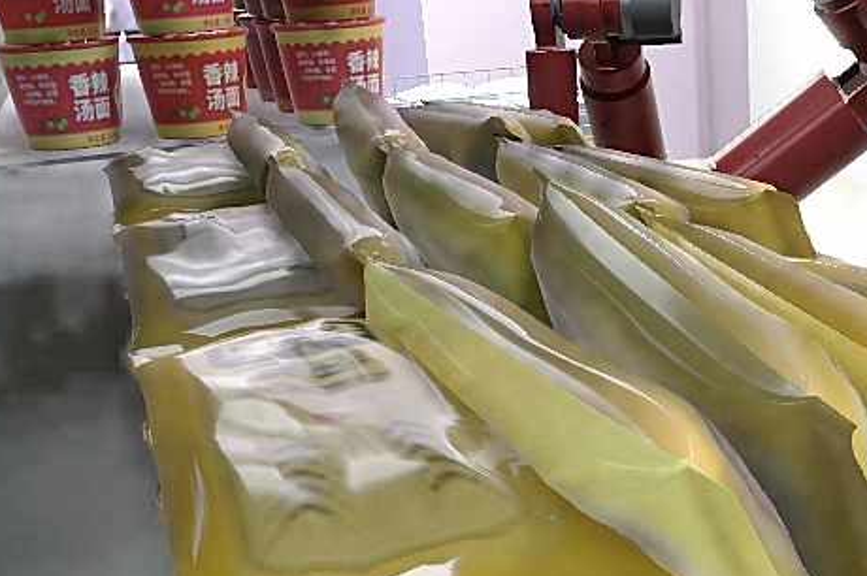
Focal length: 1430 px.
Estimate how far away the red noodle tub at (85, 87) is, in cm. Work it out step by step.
Real size ≈ 9.6 cm
Opposite edges: (11, 99), (118, 90)
Size in pixels = √((118 - 11)² + (99 - 90)²) = 107 px
Depth = focal length · real size / size in pixels = 1430 · 9.6 / 107 = 128.3 cm
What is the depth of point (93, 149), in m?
1.344
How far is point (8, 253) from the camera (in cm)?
88.8
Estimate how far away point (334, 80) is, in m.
1.378
